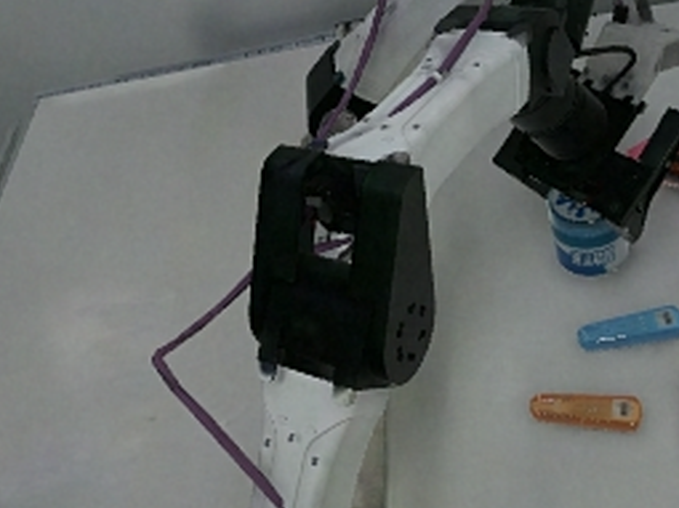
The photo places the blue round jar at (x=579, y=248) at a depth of 92 centimetres.
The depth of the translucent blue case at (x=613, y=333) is 89 centimetres.
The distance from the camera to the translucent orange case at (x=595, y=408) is 85 centimetres.
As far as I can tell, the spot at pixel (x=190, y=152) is 123 centimetres from the camera.
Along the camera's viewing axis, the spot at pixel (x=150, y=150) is 125 centimetres out.
